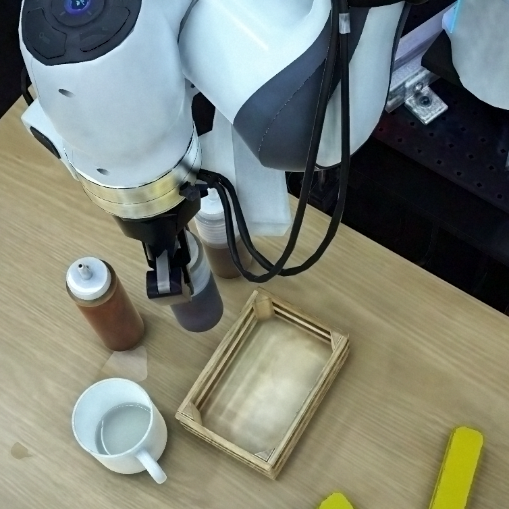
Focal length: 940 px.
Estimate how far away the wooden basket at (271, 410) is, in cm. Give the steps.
True size ≈ 16.3 cm
Opposite edges: (222, 450), (305, 310)
Size in pixels = √((305 − 222)² + (450 − 310)²) = 163 px
Distance = focal length × true size / size in pixels = 940 × 16.3 / 163 = 94.0 cm
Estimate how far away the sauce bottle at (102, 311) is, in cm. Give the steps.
True size ≈ 4.7 cm
Opposite edges: (87, 321), (128, 295)
Size in pixels = √((128 − 87)² + (321 − 295)²) = 49 px
Distance = focal length × true size / size in pixels = 940 × 4.7 / 49 = 90.2 cm
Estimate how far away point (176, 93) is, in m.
0.568
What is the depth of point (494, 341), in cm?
100.4
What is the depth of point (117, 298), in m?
0.912
